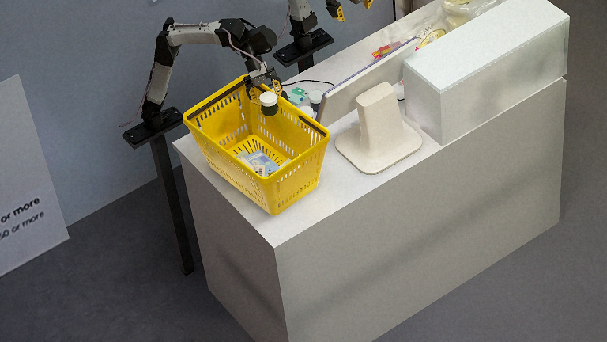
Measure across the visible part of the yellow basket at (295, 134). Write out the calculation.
Physical span ~ 45.2 cm
Edge pixels: (206, 99), (316, 186)
Span in pixels = sqrt((316 - 206)**2 + (186 - 99)**2) = 140 px
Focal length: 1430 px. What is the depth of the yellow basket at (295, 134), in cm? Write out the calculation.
Distance from the camera = focal length * physical span / span in pixels = 1430 * 45.2 / 140 = 461.7 cm
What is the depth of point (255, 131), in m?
4.728
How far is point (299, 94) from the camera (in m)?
4.861
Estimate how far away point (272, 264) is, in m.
4.499
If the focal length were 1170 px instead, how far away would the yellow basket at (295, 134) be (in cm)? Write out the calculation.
Distance from the camera = focal length * physical span / span in pixels = 1170 * 45.2 / 140 = 377.7 cm
